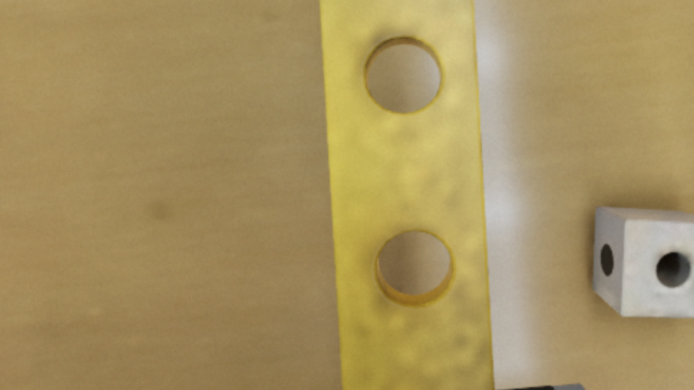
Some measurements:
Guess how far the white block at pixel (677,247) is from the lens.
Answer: about 13.6 centimetres
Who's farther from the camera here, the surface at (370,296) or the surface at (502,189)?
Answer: the surface at (502,189)
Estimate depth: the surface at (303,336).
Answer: about 18.2 centimetres
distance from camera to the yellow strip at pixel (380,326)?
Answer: about 7.8 centimetres
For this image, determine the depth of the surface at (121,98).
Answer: about 17.8 centimetres
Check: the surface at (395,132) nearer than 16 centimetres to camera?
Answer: yes
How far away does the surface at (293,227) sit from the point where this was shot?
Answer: about 17.7 centimetres
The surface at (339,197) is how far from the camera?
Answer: about 7.6 centimetres
